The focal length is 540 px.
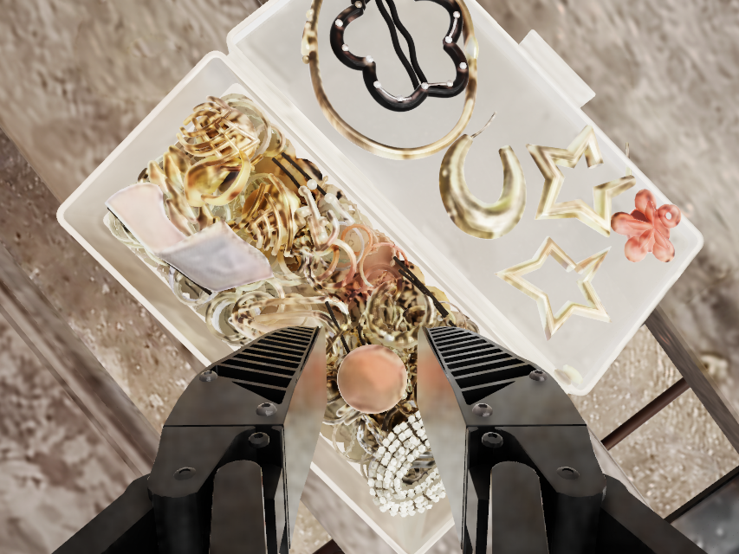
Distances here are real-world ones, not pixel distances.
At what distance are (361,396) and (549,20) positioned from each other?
0.142 meters

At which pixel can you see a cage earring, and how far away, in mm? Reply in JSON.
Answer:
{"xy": [213, 138], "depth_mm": 163}

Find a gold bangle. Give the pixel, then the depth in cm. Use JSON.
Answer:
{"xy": [394, 152], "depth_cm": 16.3}

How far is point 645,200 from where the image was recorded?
17.8 cm

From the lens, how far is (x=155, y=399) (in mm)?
671

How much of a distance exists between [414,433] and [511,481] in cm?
9.4

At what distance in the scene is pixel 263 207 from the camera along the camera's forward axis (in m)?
0.172

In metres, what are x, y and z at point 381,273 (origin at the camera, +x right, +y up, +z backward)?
(0.004, 0.001, -0.184)

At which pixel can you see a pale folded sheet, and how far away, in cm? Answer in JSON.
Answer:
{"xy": [228, 267], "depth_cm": 16.7}

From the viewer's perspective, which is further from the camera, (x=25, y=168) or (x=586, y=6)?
(x=25, y=168)

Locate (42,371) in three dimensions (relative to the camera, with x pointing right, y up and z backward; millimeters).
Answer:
(-116, -34, -189)

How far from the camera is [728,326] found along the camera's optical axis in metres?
0.189

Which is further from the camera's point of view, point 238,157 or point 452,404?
point 238,157

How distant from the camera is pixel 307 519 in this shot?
2.233 ft

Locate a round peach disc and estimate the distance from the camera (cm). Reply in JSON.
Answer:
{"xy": [383, 371], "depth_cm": 17.3}

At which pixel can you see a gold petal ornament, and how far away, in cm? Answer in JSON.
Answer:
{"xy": [178, 210], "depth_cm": 17.1}

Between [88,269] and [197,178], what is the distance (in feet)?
1.883

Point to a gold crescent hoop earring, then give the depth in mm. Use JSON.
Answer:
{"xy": [507, 211], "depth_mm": 166}

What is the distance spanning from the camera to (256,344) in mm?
136

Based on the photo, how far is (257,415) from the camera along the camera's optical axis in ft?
0.330

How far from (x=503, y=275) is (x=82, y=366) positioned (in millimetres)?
155

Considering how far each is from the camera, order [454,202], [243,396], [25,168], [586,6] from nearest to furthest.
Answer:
[243,396] < [454,202] < [586,6] < [25,168]

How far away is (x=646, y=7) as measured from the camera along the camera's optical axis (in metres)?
0.184
